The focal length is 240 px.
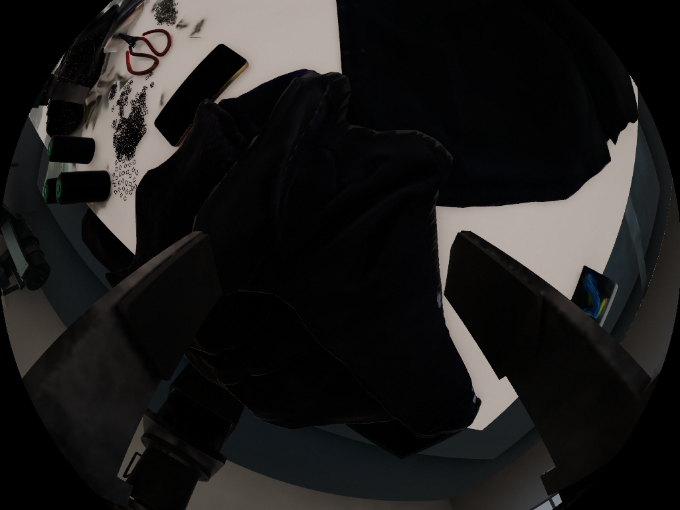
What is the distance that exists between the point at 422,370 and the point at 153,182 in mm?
459

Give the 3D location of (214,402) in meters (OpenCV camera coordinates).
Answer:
(-0.224, 0.263, 0.322)

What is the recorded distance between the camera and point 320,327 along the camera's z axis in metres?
0.249

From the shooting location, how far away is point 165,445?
195 millimetres

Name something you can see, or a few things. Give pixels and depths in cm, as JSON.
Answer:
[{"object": "black thread cone", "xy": [91, 158], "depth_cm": 24.8}, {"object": "black garment", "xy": [325, 181], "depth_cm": 19.0}, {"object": "black smartphone", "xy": [181, 116], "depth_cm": 24.0}]

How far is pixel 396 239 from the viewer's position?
0.224m

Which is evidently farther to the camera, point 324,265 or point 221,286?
point 324,265

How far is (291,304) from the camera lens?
23.9 centimetres

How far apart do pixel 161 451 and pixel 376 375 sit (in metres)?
0.358

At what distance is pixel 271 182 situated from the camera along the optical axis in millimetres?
157

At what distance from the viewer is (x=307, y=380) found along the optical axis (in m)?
0.271

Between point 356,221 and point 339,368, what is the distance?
0.622 ft

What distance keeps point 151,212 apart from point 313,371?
292 millimetres

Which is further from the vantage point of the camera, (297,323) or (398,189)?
(297,323)

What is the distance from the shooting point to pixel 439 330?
305mm

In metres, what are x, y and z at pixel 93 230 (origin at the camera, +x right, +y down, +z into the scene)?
(-1.017, -0.100, 0.582)

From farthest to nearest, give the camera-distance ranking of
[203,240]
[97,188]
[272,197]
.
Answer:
[97,188], [272,197], [203,240]

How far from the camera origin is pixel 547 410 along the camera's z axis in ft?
0.089
